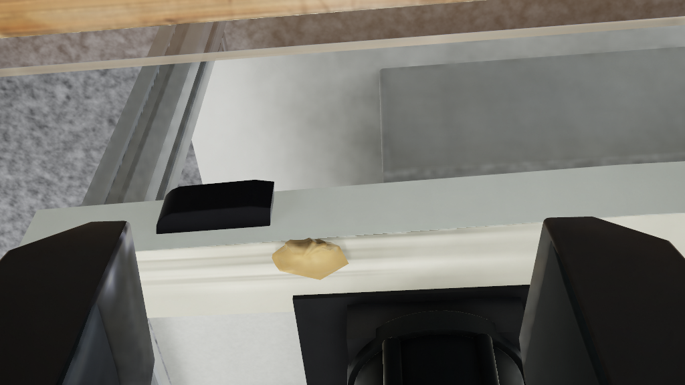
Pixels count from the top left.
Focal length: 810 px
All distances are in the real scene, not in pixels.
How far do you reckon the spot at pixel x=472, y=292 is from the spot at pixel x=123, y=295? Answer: Somewhere around 12.9 inches.
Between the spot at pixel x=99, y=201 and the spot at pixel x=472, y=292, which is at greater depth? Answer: The spot at pixel x=99, y=201 is the more distant one.
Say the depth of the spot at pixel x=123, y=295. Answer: The spot at pixel x=123, y=295 sits about 3.3 inches away.
